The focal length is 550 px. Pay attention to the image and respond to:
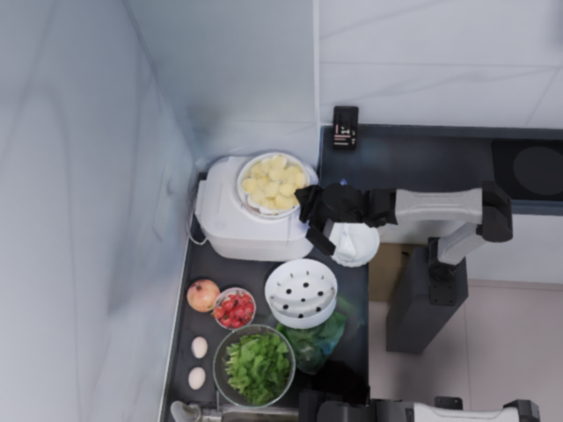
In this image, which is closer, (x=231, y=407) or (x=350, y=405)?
(x=350, y=405)

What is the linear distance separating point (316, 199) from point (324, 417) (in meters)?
0.516

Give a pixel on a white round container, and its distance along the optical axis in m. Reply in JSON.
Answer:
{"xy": [295, 272], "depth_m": 1.556}

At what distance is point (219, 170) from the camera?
59.37 inches

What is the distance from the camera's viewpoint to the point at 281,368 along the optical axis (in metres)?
1.370

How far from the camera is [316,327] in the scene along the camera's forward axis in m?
1.439

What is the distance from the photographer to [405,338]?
2013 millimetres

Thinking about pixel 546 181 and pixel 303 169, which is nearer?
pixel 303 169

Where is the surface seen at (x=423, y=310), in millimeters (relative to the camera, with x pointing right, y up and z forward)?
(431, -303, 1665)

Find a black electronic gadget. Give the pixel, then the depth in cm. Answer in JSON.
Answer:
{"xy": [347, 121], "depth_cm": 166.2}

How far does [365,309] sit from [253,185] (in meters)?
0.457

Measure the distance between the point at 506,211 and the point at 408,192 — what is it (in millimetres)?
211

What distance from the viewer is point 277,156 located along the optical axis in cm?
144.6

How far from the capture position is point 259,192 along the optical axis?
4.633 ft

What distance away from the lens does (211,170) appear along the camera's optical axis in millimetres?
1510

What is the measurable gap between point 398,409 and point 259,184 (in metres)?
0.666

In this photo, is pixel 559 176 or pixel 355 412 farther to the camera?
pixel 559 176

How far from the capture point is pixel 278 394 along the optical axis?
1323mm

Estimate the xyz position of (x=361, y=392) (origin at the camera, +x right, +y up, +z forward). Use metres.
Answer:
(0.203, -0.463, 1.397)

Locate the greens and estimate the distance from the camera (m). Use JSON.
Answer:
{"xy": [244, 363], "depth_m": 1.377}
